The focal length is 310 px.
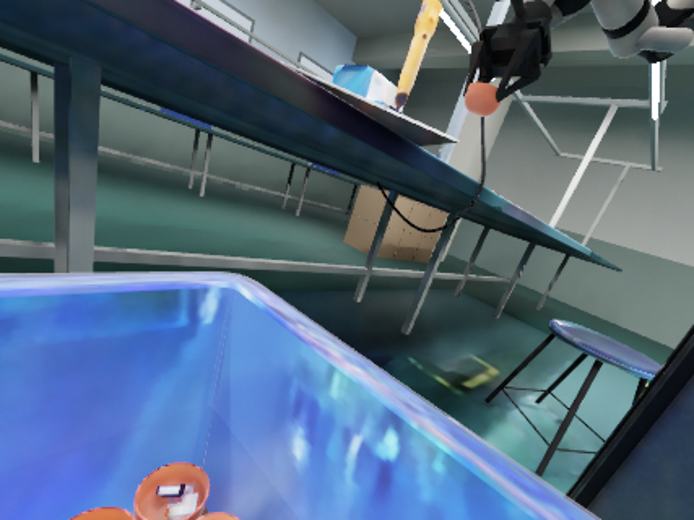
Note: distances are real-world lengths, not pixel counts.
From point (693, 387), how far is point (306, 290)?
1.736 metres

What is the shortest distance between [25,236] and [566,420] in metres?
2.345

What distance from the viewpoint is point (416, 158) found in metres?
0.504

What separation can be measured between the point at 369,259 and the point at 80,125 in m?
1.516

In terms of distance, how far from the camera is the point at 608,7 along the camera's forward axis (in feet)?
1.897

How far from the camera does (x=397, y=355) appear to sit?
4.778 feet

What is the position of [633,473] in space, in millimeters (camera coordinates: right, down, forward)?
(365, 276, 355)

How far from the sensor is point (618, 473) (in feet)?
1.200

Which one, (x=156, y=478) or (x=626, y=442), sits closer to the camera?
(x=156, y=478)

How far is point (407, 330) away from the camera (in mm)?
1724

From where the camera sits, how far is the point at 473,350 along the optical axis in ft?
5.969

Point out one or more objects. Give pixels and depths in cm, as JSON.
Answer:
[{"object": "round stool", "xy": [594, 348], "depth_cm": 94.6}, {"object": "cardboard sheet", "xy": [358, 101], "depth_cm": 37.9}]

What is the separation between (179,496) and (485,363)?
174.8 centimetres

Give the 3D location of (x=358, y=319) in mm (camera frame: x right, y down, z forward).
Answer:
(73, 367, 1741)

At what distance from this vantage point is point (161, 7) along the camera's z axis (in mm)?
259

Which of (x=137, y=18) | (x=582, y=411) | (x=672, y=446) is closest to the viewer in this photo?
(x=137, y=18)

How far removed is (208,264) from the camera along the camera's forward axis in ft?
4.239

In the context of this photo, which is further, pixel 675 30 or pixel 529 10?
pixel 675 30
